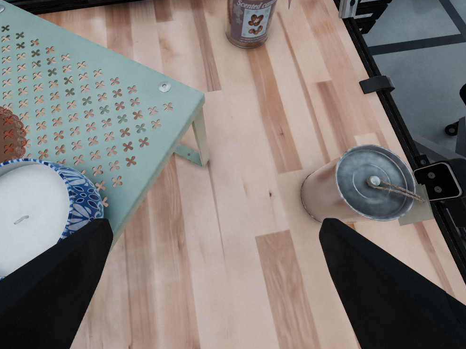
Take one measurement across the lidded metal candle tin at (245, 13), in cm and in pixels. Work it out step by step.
Real size ~ 7.1 cm
Opposite edges: (226, 11), (273, 16)
Size in the image = sqrt((273 - 226)**2 + (16 - 11)**2) = 47 px
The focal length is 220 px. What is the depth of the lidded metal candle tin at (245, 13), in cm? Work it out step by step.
Distance from the camera = focal length * real size / size in the image = 220 * 7.1 / 47 = 33.2 cm
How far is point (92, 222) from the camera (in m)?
0.077
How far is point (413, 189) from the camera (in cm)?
20.5
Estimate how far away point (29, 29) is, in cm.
18.2
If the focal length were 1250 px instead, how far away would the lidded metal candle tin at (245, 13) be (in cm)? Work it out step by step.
Distance from the camera = focal length * real size / size in the image = 1250 * 7.1 / 47 = 188.8 cm
